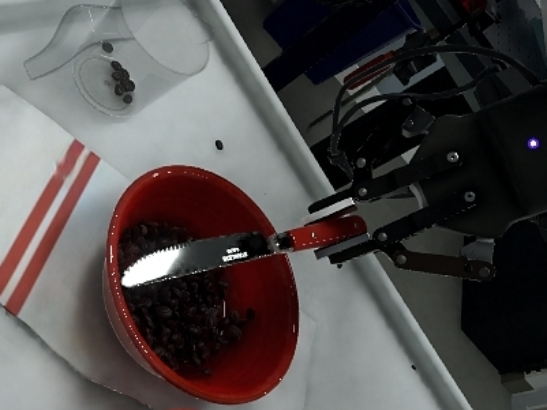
Can you tell me which is farther away, the knife at pixel (182, 256) or the clear container at pixel (105, 59)?
Answer:
The clear container.
the depth at point (153, 273)?
Answer:
28.9 cm.
depth of point (445, 70)
Answer:
81.7 cm.
In the actual world, the clear container at pixel (105, 59) is how far from the knife at pixel (182, 256)?
Answer:
18.5 cm.
What's the z-distance of point (225, 339) from the camera?
Answer:
43.9 cm.
